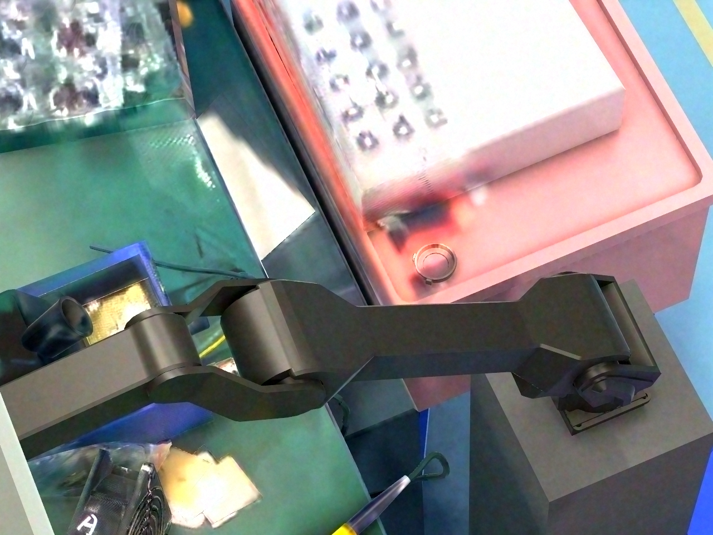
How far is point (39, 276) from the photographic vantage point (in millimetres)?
1667

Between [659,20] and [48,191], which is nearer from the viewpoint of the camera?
[48,191]

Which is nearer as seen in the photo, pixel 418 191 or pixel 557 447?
pixel 557 447

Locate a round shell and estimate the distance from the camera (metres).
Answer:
[431, 266], 1.889 metres

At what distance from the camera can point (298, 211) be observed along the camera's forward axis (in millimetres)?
1944

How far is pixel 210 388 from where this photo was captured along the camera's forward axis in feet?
4.217

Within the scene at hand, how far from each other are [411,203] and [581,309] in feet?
1.448

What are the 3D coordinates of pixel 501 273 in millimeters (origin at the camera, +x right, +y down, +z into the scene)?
(129, 6, 1874)

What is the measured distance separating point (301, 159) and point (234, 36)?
0.139 meters

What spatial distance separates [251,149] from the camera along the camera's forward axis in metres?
1.976

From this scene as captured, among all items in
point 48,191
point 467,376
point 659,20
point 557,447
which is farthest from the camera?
point 659,20

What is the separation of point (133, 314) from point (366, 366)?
9.28 inches

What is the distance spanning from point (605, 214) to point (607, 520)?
345mm

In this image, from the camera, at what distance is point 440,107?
6.153 feet

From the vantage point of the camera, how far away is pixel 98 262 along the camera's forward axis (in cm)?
157.2

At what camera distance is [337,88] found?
1889 millimetres

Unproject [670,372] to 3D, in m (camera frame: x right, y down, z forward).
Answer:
(0.240, 0.080, 1.609)

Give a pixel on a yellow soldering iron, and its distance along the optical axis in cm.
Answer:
(396, 489), 156.5 cm

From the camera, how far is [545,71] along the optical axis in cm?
188.7
